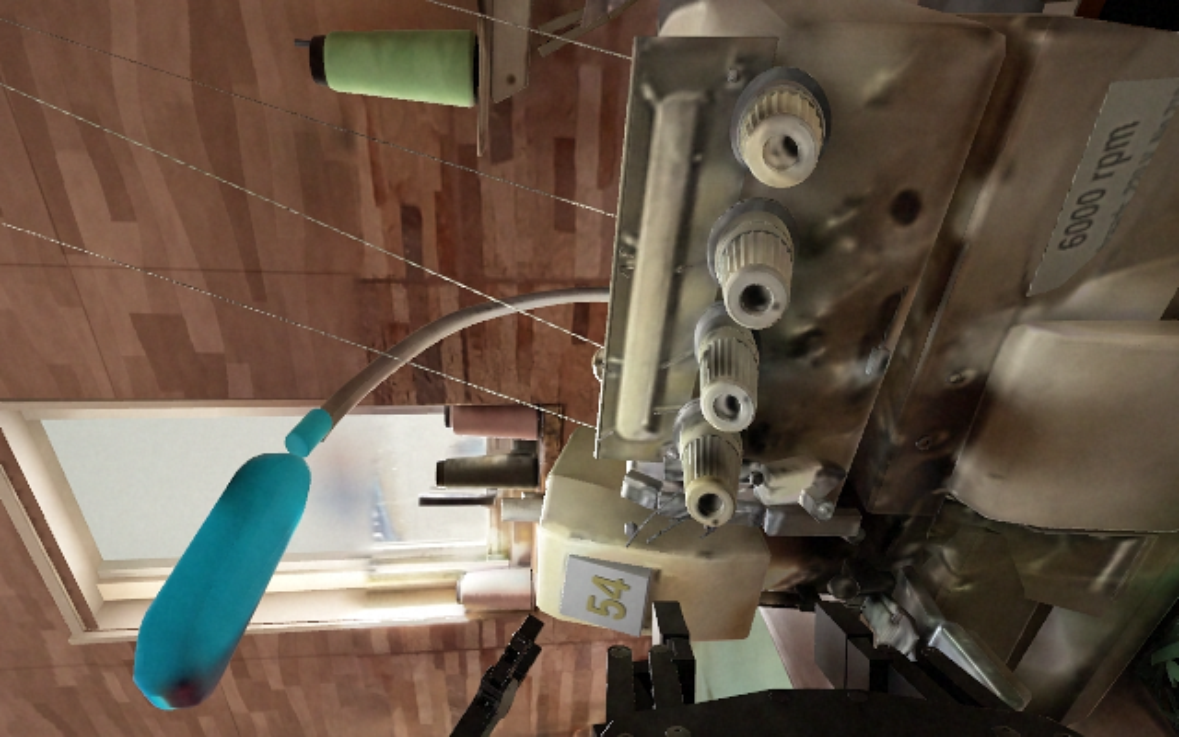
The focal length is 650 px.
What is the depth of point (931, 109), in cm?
17.5
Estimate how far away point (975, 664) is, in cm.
21.9
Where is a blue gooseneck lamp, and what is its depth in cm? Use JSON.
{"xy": [220, 551], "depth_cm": 17.8}
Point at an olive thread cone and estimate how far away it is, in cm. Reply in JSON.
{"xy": [470, 470], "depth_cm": 78.0}
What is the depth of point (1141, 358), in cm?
18.9
